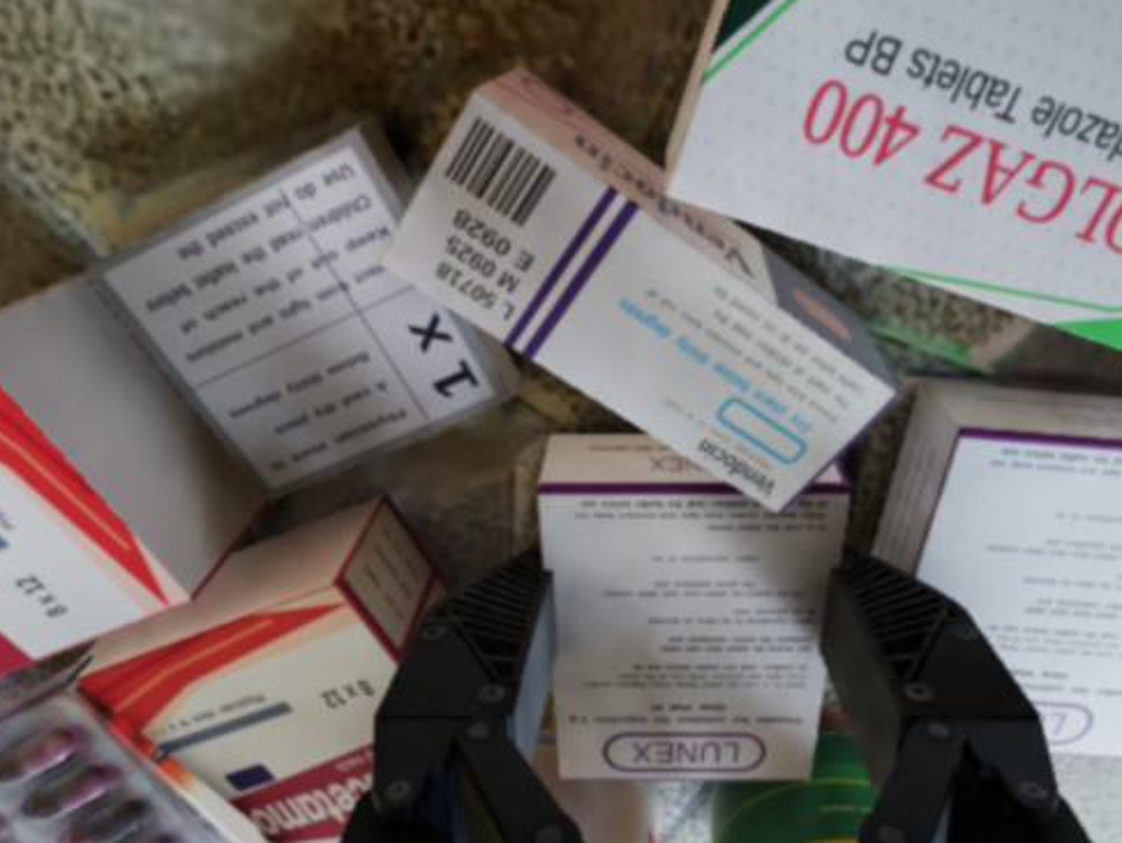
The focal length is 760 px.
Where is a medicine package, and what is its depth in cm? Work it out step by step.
Location: (266, 280)
Edge pixels: (233, 191), (373, 456)
Apparent span = sqrt((373 - 233)^2 + (456 - 191)^2) = 300 px
Real span: about 6.8 cm
Distance = focal length * real span / apparent span = 760 * 6.8 / 300 = 17.2 cm
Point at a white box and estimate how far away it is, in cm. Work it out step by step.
Location: (592, 296)
Edge pixels: (436, 156), (865, 429)
Apparent span = sqrt((865 - 436)^2 + (429 - 156)^2) = 508 px
Real span: about 9.5 cm
Distance = focal length * real span / apparent span = 760 * 9.5 / 508 = 14.2 cm
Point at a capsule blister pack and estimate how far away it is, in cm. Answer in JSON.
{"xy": [49, 832], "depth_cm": 20.3}
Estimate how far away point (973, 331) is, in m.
0.188
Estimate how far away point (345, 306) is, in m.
0.172
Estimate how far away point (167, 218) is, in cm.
17.6
